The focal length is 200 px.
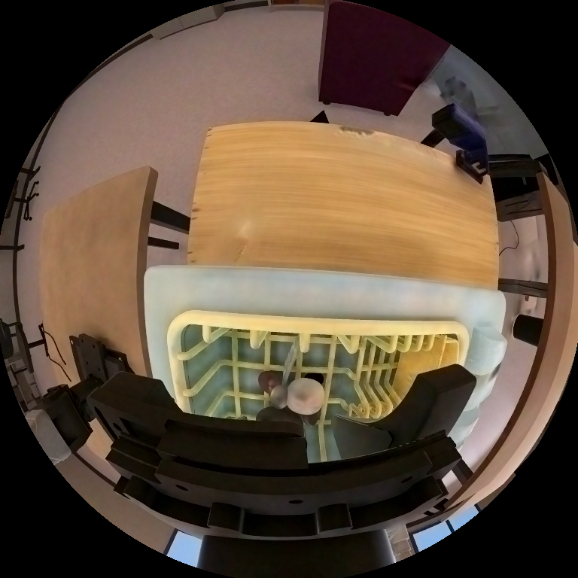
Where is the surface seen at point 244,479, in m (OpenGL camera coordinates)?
(-0.007, -0.030, -0.021)

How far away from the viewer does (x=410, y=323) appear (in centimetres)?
9.1

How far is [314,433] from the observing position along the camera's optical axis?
15.4cm

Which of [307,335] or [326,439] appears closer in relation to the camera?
[307,335]

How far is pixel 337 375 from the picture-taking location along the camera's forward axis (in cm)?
15.7

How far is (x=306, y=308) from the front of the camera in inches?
3.88

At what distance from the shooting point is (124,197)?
0.679ft

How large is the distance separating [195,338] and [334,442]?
147 millimetres

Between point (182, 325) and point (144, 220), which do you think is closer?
point (182, 325)

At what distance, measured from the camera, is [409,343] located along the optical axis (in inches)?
3.60

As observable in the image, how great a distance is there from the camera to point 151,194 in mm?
220

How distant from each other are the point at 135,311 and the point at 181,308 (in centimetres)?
19.2

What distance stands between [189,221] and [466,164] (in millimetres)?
555

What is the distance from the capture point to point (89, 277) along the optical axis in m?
0.221

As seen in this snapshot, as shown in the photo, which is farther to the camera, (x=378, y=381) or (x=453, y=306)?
(x=378, y=381)

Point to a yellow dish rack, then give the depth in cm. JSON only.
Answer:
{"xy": [435, 355], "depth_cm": 9.6}

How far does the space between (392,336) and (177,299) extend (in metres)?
0.117

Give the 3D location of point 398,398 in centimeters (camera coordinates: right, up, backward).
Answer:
(7.7, -7.7, -11.4)
